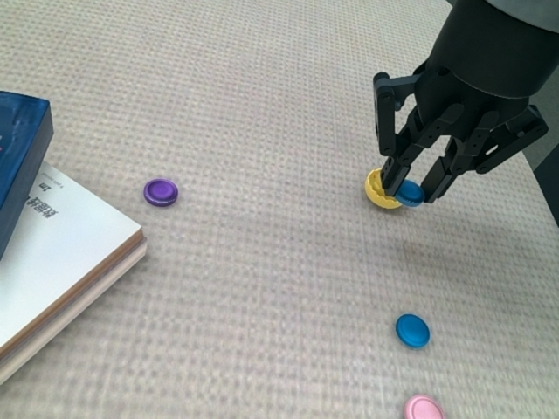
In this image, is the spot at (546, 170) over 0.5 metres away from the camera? Yes
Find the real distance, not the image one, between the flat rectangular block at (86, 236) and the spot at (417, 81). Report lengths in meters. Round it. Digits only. 0.25
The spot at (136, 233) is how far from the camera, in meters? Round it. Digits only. 0.35
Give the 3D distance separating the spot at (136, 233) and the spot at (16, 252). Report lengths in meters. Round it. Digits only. 0.08
